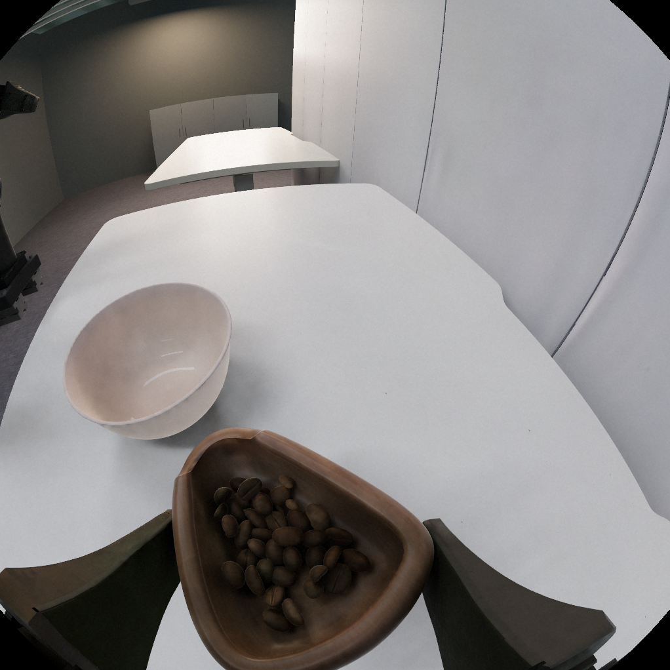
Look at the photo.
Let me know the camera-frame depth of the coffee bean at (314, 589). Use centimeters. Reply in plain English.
6.9 cm.
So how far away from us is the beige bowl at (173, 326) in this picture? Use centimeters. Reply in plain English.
Around 26.2 cm.
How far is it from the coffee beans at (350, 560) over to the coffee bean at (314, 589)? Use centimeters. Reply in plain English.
About 1.6 cm.
